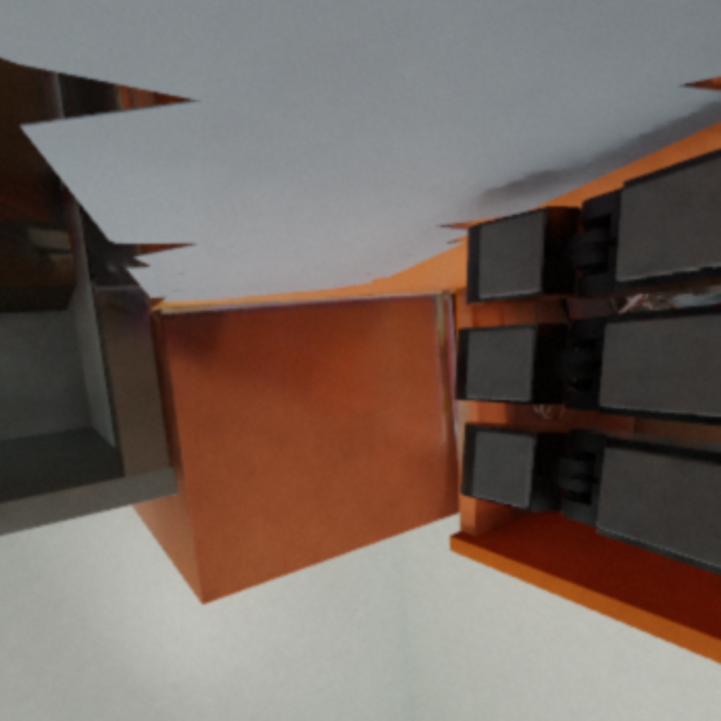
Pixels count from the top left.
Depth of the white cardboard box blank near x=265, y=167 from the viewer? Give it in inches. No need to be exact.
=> 5 inches.
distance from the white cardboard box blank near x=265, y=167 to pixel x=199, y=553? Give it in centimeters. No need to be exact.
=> 38 centimeters.
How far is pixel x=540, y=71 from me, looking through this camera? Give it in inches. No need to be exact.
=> 4 inches.
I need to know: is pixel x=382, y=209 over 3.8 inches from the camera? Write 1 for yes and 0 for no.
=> 1
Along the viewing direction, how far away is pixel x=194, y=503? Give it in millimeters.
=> 391 millimeters.
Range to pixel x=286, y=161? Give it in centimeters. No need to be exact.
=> 13 centimeters.
